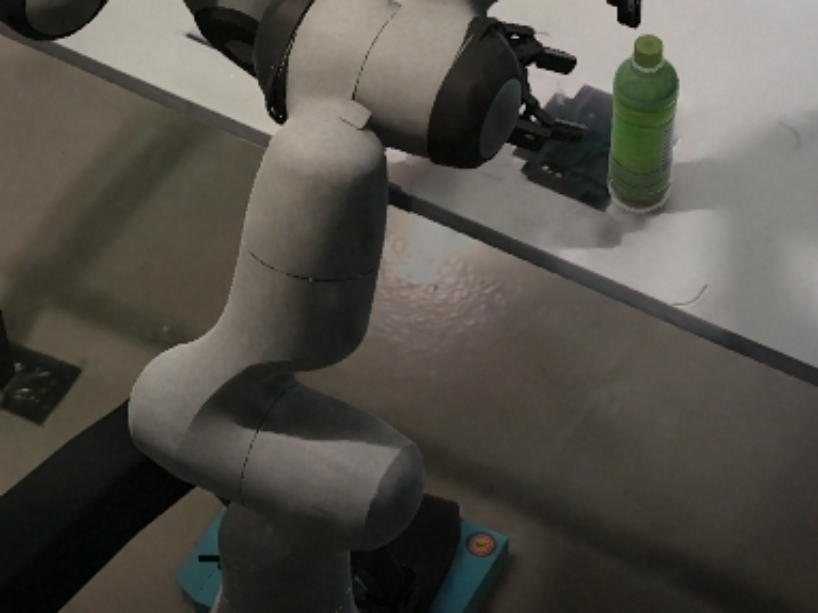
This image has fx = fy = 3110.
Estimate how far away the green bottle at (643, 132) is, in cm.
311.0
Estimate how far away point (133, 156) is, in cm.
419.0
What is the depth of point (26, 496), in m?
3.15
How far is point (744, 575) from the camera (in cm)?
380.6
